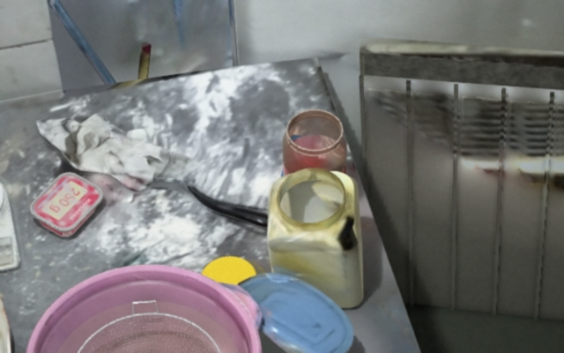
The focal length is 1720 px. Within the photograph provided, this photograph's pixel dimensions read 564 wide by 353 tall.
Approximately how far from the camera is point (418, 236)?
363.7cm

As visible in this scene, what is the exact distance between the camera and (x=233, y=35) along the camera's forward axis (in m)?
3.31

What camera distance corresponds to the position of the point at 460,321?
376.1 cm

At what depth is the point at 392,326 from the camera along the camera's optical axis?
9.430ft

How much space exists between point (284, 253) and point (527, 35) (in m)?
0.92

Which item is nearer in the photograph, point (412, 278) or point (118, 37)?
point (412, 278)

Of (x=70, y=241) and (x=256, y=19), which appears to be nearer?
(x=70, y=241)

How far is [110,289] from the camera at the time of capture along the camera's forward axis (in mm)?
2803

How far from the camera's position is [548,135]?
336.2 cm

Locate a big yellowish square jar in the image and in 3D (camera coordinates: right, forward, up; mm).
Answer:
(316, 244), at (56, 2751, -108)

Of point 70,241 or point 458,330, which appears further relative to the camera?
point 458,330

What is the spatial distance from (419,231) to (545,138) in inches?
15.22

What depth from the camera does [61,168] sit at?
10.206 ft

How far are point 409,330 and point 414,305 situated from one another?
36.56 inches

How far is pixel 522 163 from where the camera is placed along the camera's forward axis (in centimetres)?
343.6

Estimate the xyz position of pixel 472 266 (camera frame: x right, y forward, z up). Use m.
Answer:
(0.407, 3.678, -0.191)

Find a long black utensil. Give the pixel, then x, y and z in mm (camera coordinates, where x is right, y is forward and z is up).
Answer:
(240, 214), at (-73, 3001, -67)

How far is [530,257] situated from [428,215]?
9.44 inches

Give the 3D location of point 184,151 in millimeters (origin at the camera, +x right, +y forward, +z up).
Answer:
(-177, 3131, 46)
